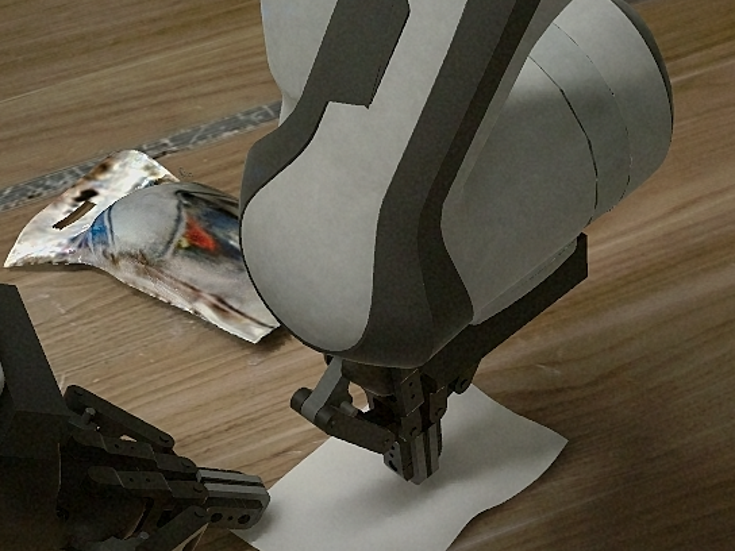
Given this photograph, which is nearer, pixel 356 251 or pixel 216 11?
pixel 356 251

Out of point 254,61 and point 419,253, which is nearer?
point 419,253

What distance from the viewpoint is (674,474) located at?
1.008 m

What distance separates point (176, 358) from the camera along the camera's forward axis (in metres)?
1.095

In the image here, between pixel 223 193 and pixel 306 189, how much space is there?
0.481 m

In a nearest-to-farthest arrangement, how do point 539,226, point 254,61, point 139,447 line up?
point 539,226
point 139,447
point 254,61

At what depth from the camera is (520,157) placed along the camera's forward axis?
71.1cm

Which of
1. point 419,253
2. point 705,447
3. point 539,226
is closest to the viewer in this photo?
point 419,253

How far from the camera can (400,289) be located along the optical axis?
687 mm

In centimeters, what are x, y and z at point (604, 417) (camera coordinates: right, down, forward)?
(12.3, 7.4, 103.9)

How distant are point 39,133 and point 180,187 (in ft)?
0.464

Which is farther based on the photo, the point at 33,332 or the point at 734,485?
the point at 734,485

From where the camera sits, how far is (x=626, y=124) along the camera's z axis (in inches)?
29.09

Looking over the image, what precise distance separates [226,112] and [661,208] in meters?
0.283

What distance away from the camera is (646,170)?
0.763 metres

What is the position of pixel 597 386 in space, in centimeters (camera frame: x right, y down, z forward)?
(12.2, 5.9, 105.5)

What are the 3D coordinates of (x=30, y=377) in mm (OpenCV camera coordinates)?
(-144, 43, 851)

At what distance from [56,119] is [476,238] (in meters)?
0.612

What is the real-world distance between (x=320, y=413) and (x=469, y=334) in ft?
0.354

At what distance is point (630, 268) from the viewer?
111.9 centimetres

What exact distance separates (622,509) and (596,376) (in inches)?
3.63

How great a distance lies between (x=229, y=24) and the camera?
4.319ft

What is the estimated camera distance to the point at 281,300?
717 millimetres
